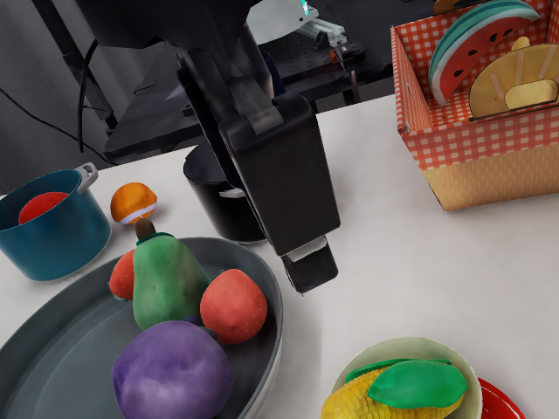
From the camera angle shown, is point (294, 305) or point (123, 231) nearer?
point (294, 305)

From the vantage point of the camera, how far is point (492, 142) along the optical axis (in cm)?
35.7

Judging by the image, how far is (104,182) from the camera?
0.72 metres

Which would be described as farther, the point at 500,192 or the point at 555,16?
the point at 555,16

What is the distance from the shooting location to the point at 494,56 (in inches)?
21.65

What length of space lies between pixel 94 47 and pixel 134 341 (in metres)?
0.74

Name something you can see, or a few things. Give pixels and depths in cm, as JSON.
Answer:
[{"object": "orange toy", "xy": [128, 202], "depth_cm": 55.1}, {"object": "blue pot", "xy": [76, 245], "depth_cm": 52.0}, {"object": "watermelon slice toy", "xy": [448, 63], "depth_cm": 51.8}, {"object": "purple eggplant plushie", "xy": [197, 364], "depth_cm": 29.3}, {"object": "red strawberry plushie", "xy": [237, 323], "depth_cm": 33.8}]

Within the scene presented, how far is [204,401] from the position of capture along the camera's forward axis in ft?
0.94

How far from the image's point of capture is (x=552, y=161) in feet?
1.22

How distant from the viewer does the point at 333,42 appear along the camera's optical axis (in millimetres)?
792

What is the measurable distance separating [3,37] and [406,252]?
1.78m

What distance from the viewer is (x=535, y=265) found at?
1.133 feet

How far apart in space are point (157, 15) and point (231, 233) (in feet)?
1.08

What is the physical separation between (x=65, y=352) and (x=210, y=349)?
0.612 ft

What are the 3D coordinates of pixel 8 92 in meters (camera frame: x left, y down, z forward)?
(0.929, -0.403, 1.680)

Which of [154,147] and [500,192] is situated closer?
[500,192]

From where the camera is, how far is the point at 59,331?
440 mm

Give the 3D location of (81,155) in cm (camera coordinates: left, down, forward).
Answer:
(79.6, -21.6, 196.7)
